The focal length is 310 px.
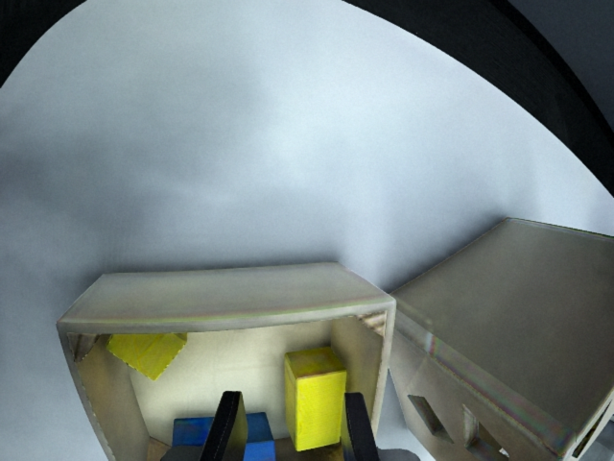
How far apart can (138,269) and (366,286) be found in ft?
0.377

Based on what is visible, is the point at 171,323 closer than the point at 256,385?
Yes

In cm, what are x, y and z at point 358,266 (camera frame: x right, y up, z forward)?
(3.0, -2.1, 18.2)

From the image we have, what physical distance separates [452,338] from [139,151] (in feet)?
0.579

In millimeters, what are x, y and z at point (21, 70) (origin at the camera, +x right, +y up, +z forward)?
(-160, 89, 106)

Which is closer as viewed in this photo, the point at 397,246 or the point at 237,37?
the point at 237,37

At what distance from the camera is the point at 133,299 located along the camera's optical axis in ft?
0.363

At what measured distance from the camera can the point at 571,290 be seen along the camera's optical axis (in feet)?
0.375

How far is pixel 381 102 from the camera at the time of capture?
16.9cm

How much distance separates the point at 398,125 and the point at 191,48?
0.125 m

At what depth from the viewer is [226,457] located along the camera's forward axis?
69 mm

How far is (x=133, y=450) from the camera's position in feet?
0.396

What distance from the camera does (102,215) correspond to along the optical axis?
136 millimetres

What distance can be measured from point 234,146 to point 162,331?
3.78 inches

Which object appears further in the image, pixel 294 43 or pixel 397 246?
pixel 397 246

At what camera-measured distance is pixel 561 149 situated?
9.11 inches

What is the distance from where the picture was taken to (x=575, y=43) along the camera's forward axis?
3.142 ft
